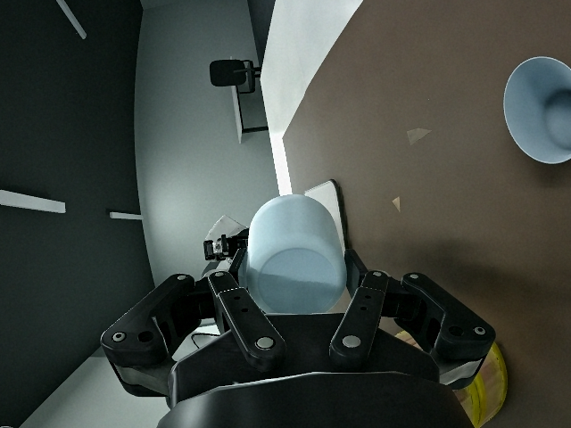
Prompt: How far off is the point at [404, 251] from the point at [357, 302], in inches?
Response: About 15.5 inches.

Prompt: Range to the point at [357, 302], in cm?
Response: About 8.5 centimeters.

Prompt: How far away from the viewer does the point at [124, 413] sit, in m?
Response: About 0.969 meters.

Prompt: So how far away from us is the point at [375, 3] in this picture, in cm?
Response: About 31.7 centimeters.

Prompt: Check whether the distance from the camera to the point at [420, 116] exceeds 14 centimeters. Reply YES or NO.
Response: YES.

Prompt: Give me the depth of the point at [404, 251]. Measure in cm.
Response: About 42.5 centimeters.

